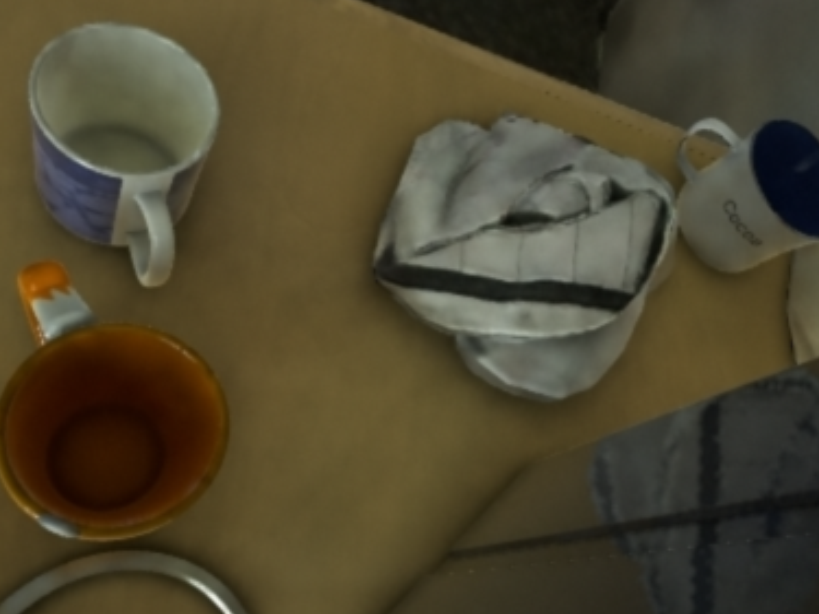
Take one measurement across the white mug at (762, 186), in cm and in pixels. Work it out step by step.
Physical span ≈ 10.3 cm
Opposite edges: (762, 122), (762, 261)
Apparent span = 261 - 122 = 139 px
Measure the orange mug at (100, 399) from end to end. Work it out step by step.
Physical span ≈ 8.4 cm
Opposite edges: (28, 515), (148, 325)
Apparent span = √((148 - 28)² + (515 - 325)²) = 225 px
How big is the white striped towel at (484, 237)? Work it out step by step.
Physical span ≈ 17.9 cm
Opposite edges: (393, 197), (641, 306)
Apparent span = √((641 - 393)² + (306 - 197)²) = 271 px
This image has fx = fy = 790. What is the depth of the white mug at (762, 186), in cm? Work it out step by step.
Distance from the camera = focal length · physical span / apparent span = 790 · 10.3 / 139 = 58.5 cm
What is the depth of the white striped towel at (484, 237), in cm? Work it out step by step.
Distance from the camera = focal length · physical span / apparent span = 790 · 17.9 / 271 = 52.2 cm
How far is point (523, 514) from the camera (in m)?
0.412
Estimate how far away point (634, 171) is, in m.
0.490
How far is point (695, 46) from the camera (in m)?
1.269
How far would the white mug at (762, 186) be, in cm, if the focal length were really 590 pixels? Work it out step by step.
Distance from the camera = focal length · physical span / apparent span = 590 · 10.3 / 139 = 43.7 cm
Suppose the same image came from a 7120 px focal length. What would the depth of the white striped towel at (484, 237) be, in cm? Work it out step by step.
Distance from the camera = focal length · physical span / apparent span = 7120 · 17.9 / 271 = 470.3 cm
